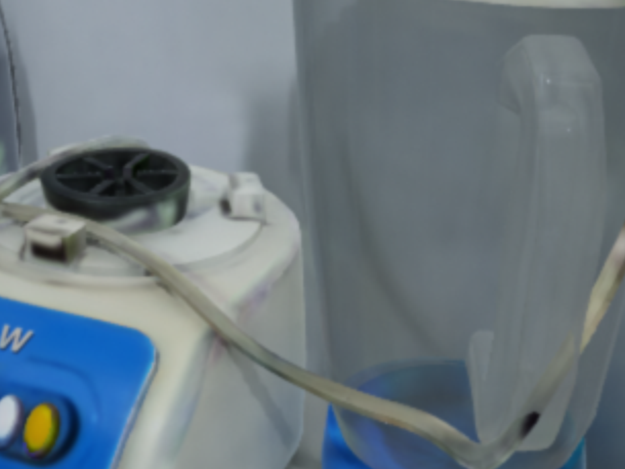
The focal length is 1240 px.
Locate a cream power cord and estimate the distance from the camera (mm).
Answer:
(433, 429), 357 mm

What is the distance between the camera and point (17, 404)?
39.6 centimetres

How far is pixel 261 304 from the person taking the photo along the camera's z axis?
0.439 metres

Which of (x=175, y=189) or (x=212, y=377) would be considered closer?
(x=212, y=377)

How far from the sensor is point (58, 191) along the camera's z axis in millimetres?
455

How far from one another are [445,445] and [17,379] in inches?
5.67

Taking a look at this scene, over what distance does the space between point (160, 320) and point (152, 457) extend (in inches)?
1.83

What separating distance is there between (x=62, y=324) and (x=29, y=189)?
4.03 inches

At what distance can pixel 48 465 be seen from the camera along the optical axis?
1.273 ft

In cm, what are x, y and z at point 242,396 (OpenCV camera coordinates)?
(-2.4, 5.7, 43.5)

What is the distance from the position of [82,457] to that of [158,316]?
2.08 inches

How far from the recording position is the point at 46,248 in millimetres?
435

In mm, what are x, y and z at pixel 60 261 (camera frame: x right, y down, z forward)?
(-88, 9, 434)

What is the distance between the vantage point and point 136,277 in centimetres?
43.6

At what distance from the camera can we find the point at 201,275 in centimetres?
44.0

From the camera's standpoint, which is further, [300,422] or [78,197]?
[300,422]

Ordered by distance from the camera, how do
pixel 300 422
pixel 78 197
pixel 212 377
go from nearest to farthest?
pixel 212 377
pixel 78 197
pixel 300 422

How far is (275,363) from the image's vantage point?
1.283ft
